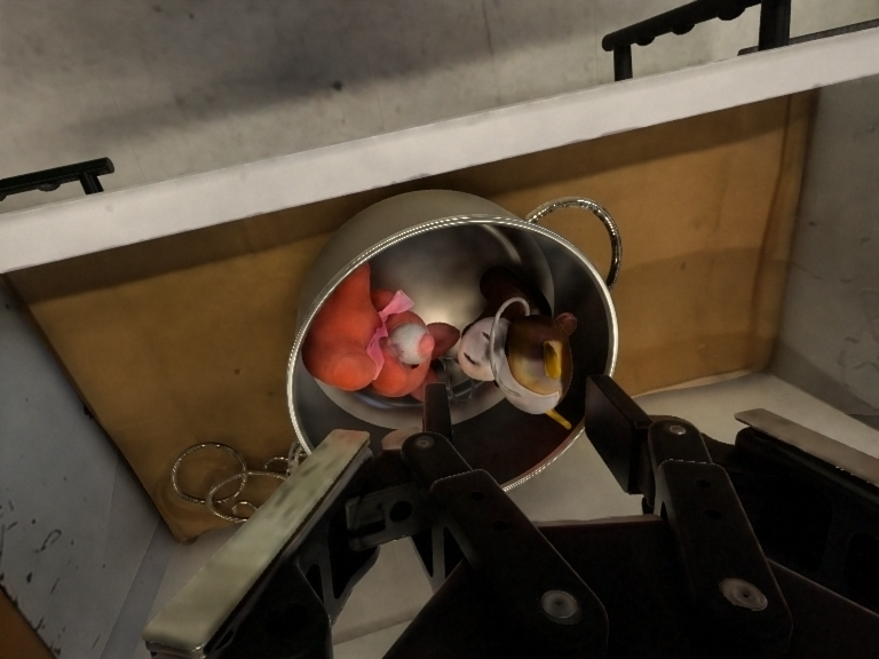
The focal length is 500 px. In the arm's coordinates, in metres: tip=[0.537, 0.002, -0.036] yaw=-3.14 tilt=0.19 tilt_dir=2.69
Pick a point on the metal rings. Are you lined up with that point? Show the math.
Metal rings: at (238, 459)
Where the gripper would land: (498, 375)
Error right in the picture ≈ -0.109 m
Error up in the picture ≈ -0.053 m
Picture right, in the arm's axes = (cos(yaw), sin(yaw)) = (cos(-3.14), sin(-3.14)) = (-1.000, -0.002)
Picture up, in the arm's axes = (-sin(yaw), cos(yaw)) = (0.002, -1.000)
Move = error right · picture right + error up · picture up = -0.109 · (-1.000, -0.002) + (-0.053) · (0.002, -1.000) = (0.109, 0.053) m
New position = tip + move = (0.537, 0.002) + (0.109, 0.053) = (0.646, 0.055) m
Distance to move = √(0.109² + 0.053²) = 0.121 m
Lined up (within 0.02 m)? 0.121 ≥ 0.02, so no
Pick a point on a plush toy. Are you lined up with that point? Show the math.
Plush toy: at (523, 347)
Where the gripper would land: (498, 375)
Error right in the picture ≈ 0.010 m
Error up in the picture ≈ 0.011 m
Picture right, in the arm's axes = (cos(yaw), sin(yaw)) = (cos(-3.14), sin(-3.14)) = (-1.000, -0.002)
Picture up, in the arm's axes = (-sin(yaw), cos(yaw)) = (0.002, -1.000)
Move = error right · picture right + error up · picture up = 0.010 · (-1.000, -0.002) + 0.011 · (0.002, -1.000) = (-0.010, -0.011) m
New position = tip + move = (0.537, 0.002) + (-0.010, -0.011) = (0.527, -0.009) m
Distance to move = √((-0.010)² + (-0.011)²) = 0.015 m
Lined up (within 0.02 m)? 0.015 < 0.02, so yes
